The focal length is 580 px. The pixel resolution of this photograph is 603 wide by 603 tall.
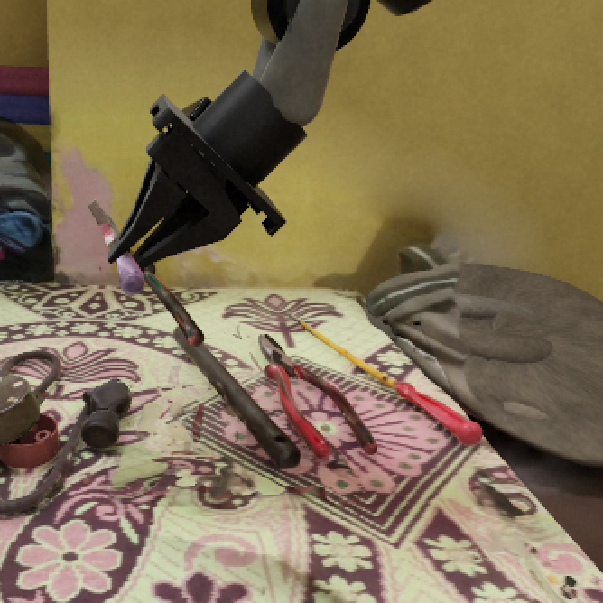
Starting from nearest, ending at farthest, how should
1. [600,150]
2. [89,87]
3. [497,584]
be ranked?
[497,584], [89,87], [600,150]

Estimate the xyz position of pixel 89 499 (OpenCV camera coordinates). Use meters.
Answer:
(-0.135, 0.121, 0.344)

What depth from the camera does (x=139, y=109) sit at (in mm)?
648

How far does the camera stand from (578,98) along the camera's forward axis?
784 millimetres

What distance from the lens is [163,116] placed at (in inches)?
12.09

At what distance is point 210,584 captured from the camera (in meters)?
0.30

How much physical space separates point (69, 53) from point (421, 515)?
1.898ft

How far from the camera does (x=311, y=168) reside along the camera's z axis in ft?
2.39

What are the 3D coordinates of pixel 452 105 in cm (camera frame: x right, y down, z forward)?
(17.1, -24.4, 74.6)

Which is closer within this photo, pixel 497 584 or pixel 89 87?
pixel 497 584

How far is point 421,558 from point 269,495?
92mm

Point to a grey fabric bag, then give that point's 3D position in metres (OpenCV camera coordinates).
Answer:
(558,340), at (0.239, 0.034, 0.639)

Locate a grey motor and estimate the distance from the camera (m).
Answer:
(8, 401), 0.350 m

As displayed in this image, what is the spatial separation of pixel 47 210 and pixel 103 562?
1.672 ft

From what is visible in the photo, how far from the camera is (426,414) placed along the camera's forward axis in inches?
20.07

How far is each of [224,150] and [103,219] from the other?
165 mm

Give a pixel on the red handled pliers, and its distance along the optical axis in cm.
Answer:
[306, 430], 43.2 cm

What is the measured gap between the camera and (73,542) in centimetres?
31.1

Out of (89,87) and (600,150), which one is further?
(600,150)

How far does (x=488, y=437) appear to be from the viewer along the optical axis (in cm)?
59.8
